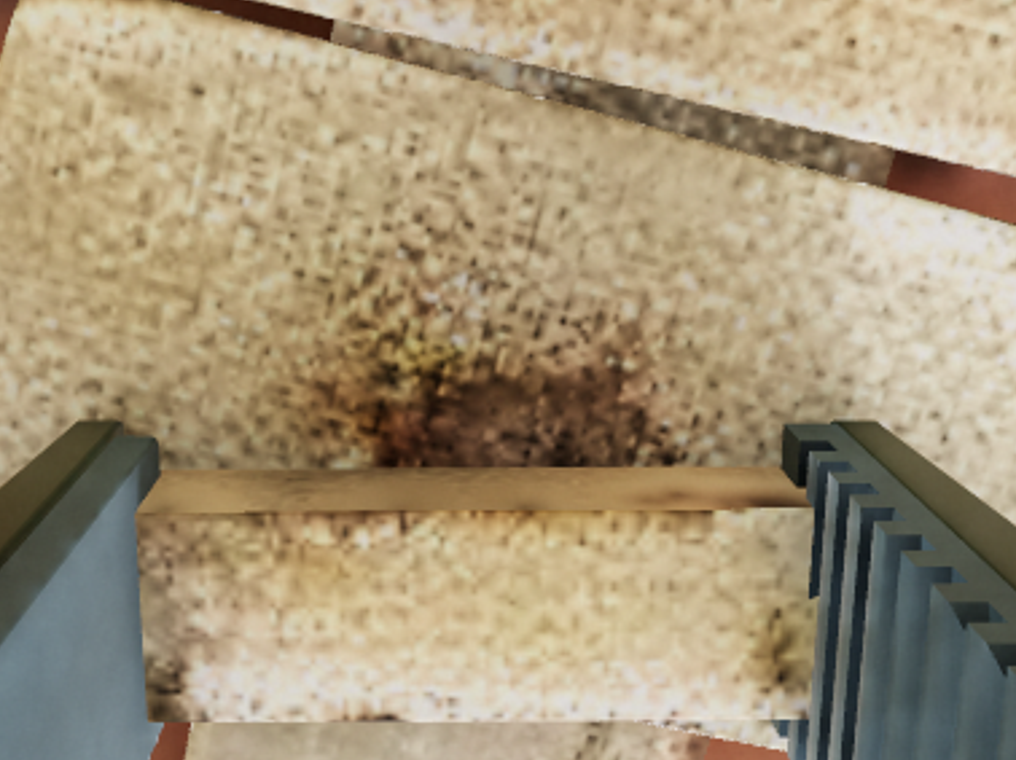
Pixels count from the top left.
Prompt: How wide is the small thin wooden block at (x=724, y=578) from the gripper's point of view? Measure in cm. Round it. Say it as you would aloud.
Response: two centimetres

Prompt: Figure out the length of the small thin wooden block at (x=724, y=578). Measure in cm. Round it. Say it as you would aloud.
Response: five centimetres

